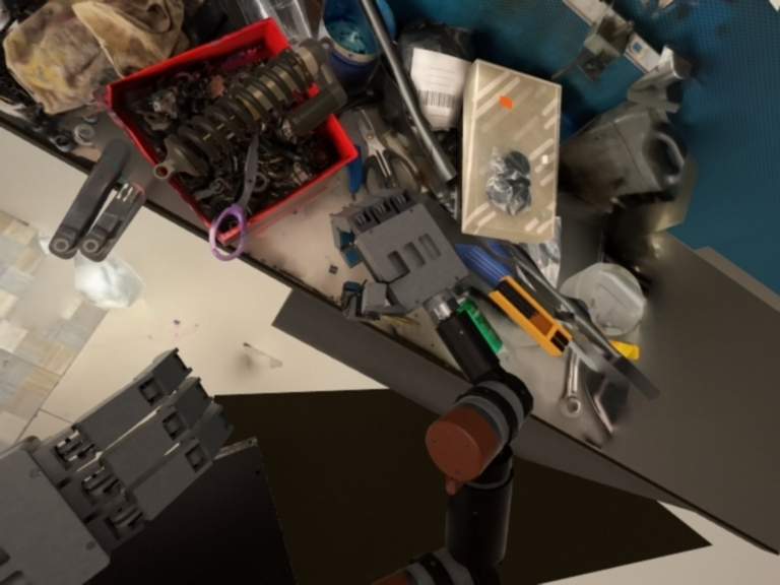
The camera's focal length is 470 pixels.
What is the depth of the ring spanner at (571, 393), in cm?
82.2
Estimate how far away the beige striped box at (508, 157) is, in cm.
74.0
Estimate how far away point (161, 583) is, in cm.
96.0
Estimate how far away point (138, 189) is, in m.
0.649
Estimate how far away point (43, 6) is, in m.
0.612
